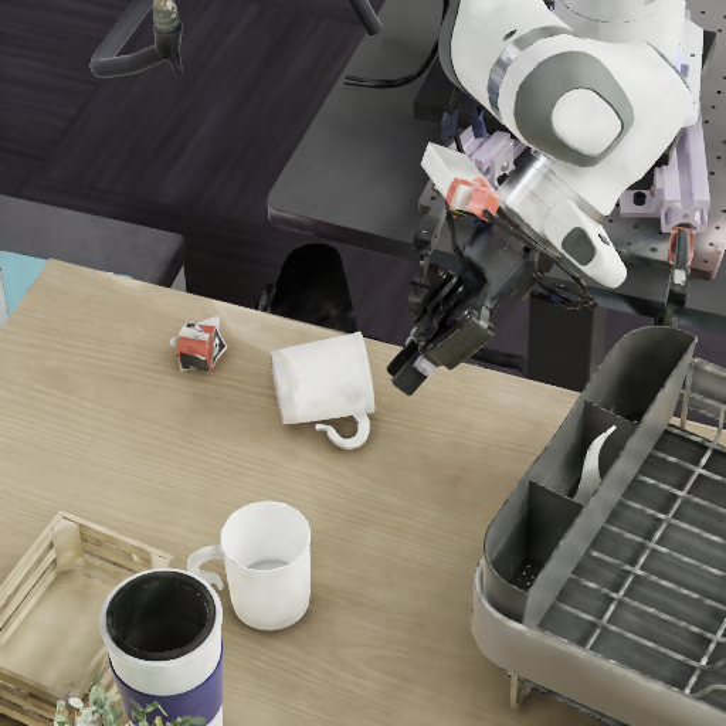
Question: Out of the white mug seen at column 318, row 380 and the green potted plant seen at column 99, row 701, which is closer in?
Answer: the green potted plant

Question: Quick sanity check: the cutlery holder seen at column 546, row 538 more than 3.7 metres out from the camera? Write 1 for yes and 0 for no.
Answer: 0

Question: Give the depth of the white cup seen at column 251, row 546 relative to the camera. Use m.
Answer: approx. 1.80 metres

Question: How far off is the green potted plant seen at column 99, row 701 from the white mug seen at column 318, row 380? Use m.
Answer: approx. 0.46 metres

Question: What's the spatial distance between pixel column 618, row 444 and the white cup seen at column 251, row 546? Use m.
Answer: approx. 0.31 metres

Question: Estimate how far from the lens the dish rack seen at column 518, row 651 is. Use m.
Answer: approx. 1.65 metres

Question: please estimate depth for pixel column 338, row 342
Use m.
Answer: approx. 1.91 metres

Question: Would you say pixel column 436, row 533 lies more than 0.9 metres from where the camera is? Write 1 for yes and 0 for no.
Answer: 1

